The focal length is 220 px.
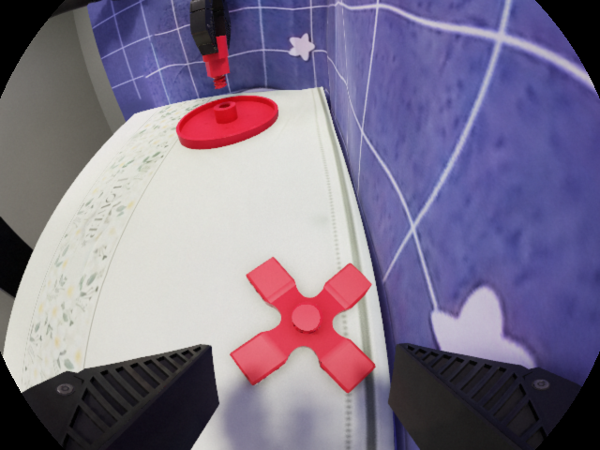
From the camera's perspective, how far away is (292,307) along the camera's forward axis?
0.169 metres

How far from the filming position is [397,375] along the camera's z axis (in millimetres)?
60

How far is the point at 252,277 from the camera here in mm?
183

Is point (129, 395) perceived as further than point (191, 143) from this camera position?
No

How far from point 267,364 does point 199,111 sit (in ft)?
1.559

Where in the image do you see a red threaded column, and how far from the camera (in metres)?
(219, 59), 0.271 metres

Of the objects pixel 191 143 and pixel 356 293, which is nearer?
pixel 356 293

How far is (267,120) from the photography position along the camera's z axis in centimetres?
34.0

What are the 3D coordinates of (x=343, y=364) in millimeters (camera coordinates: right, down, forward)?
(32, 102, 140)

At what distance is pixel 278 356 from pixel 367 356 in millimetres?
66

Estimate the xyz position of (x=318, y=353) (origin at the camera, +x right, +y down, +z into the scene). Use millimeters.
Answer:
(13, 95, 146)

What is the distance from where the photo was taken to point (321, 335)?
155mm

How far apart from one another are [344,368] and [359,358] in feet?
0.045

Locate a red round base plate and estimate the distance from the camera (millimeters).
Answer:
(248, 110), 400 millimeters

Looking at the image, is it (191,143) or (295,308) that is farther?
(191,143)

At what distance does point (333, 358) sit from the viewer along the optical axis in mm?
143

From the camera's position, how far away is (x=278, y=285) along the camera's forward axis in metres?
0.180

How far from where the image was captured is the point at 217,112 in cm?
34.6
